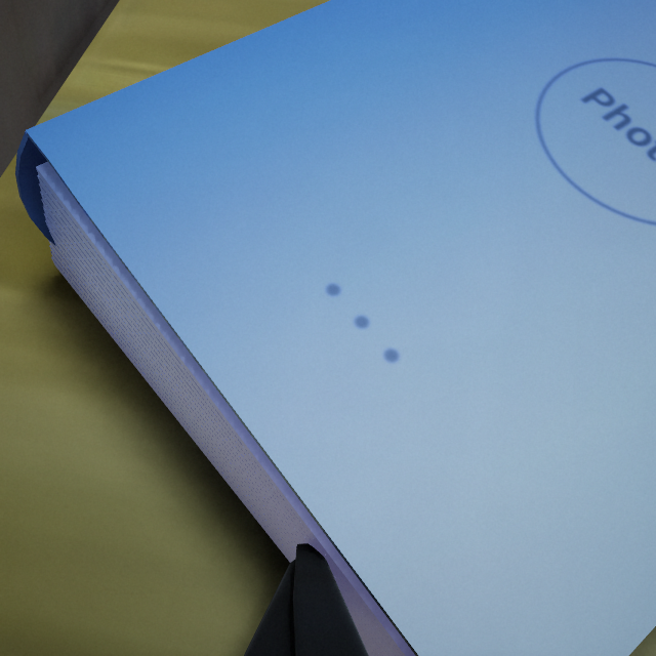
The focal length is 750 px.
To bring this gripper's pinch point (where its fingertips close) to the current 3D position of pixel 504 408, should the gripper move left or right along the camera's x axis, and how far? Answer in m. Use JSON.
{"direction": "right", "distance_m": 0.029}

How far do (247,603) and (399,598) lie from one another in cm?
3.6

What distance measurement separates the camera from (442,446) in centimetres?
10.6

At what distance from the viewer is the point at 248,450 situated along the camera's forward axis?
0.353 ft

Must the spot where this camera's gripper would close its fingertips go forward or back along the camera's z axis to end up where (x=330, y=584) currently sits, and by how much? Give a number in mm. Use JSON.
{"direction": "back", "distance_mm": 19}

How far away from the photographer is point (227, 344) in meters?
0.112

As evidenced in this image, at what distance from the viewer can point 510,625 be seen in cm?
9.5

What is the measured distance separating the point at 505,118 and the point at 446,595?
3.50 inches

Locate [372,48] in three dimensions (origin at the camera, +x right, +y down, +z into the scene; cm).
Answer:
(0.9, -5.5, 14.8)

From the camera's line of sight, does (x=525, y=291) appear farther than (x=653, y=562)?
Yes

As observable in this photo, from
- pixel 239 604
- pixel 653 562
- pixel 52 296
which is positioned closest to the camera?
pixel 653 562

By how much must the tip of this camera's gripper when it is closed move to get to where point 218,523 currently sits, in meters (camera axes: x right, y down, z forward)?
(-0.016, -0.004, 0.017)

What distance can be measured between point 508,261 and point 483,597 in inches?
2.15

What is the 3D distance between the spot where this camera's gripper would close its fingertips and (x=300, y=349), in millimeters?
35

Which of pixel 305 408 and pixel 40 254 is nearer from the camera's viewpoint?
pixel 305 408

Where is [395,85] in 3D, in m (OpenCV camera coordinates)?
(0.013, -0.046, 0.144)

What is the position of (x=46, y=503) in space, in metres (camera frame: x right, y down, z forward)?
(-0.049, 0.031, 0.131)

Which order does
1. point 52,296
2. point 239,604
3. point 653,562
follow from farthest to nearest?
1. point 52,296
2. point 239,604
3. point 653,562

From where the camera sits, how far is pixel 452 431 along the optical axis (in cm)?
10.8

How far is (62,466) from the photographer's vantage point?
136 millimetres

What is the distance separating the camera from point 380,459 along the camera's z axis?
0.104 meters

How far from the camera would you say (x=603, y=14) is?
0.161 m

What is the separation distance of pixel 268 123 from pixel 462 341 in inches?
2.12

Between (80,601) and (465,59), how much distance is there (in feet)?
0.398

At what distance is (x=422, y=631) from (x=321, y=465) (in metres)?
0.025

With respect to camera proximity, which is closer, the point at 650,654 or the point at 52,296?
the point at 650,654

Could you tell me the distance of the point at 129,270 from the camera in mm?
117
